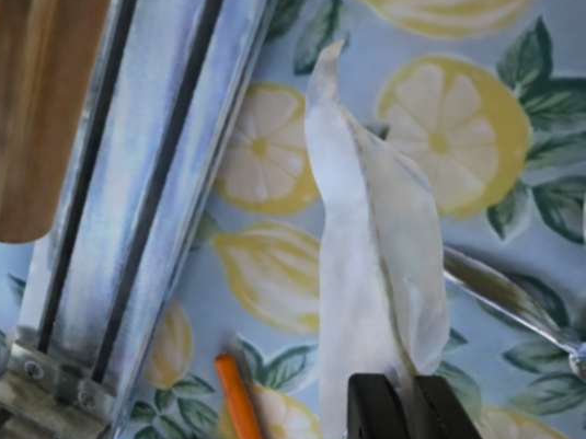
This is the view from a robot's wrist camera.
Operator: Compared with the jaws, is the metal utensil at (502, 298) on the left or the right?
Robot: right
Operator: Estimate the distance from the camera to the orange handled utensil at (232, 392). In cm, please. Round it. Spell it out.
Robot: forty-nine centimetres
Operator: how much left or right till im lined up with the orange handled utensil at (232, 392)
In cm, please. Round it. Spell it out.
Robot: four centimetres left
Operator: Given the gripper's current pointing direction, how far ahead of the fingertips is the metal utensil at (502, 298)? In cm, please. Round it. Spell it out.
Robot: twenty-three centimetres
